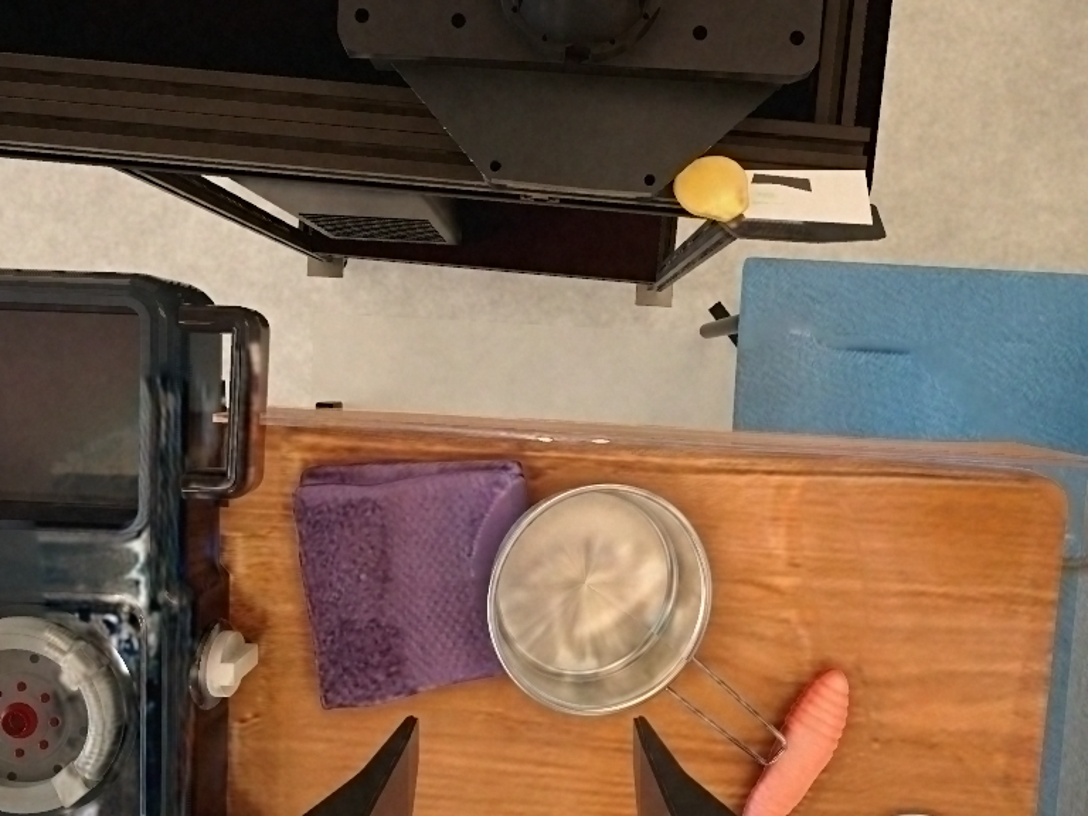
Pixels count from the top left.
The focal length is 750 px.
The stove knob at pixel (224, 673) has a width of 0.8 in.
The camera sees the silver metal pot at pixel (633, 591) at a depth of 13.5 in.
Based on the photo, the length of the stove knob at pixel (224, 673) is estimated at 1.1 in.
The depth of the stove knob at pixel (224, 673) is 12.7 in.
